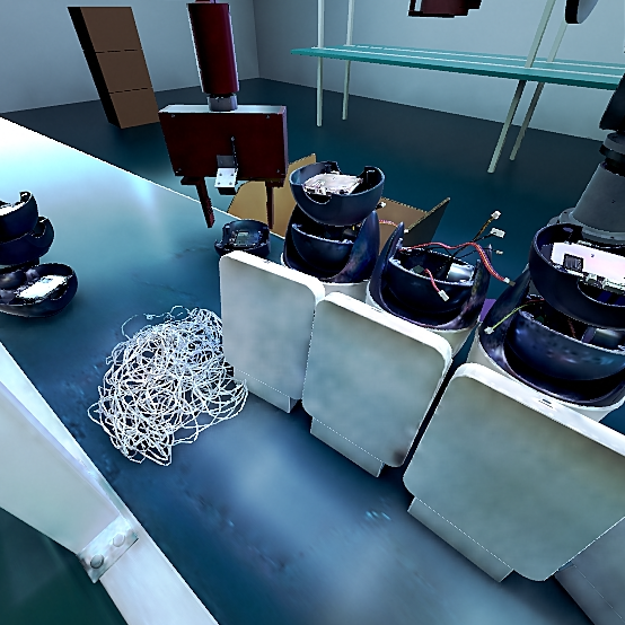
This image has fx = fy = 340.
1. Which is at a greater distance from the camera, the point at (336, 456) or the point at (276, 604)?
Looks like the point at (336, 456).
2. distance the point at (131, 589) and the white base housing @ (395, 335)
They're about 278 millimetres apart.
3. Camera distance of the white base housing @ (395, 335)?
Maybe 243 millimetres.
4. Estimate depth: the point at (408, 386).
It's roughly 255 millimetres from the lens.
